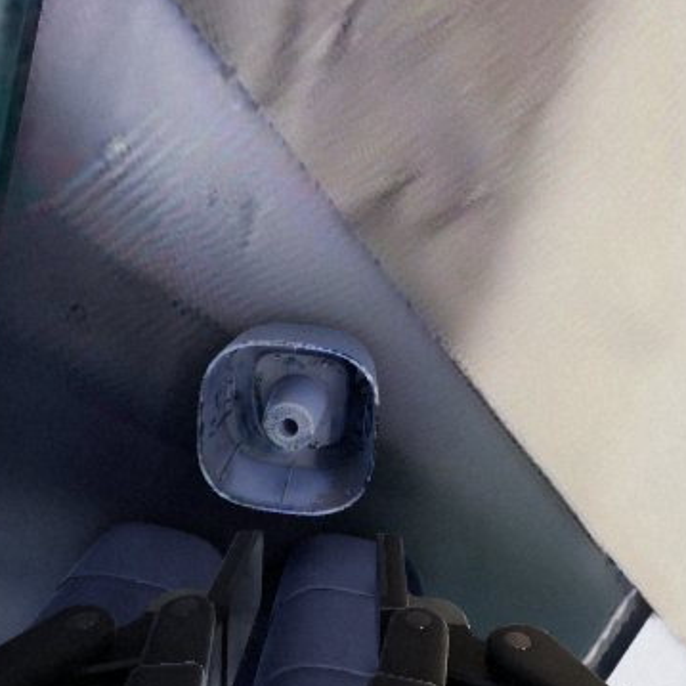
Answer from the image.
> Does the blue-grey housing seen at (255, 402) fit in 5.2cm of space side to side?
Nope.
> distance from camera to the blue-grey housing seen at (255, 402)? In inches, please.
10.7in.
